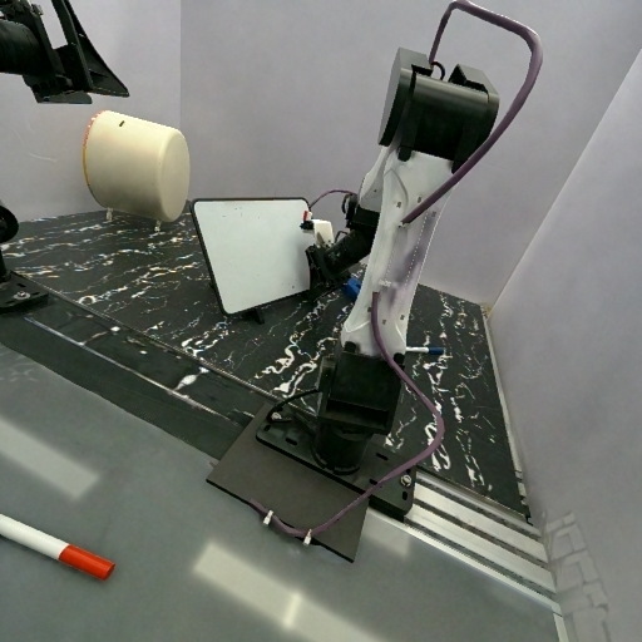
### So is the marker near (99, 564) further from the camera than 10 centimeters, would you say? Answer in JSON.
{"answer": true}

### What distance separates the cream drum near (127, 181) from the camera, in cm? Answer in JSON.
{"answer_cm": 76.7}

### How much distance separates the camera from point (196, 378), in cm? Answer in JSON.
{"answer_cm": 46.8}

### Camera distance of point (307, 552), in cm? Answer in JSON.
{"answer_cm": 31.1}

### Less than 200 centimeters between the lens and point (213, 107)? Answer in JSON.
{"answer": true}

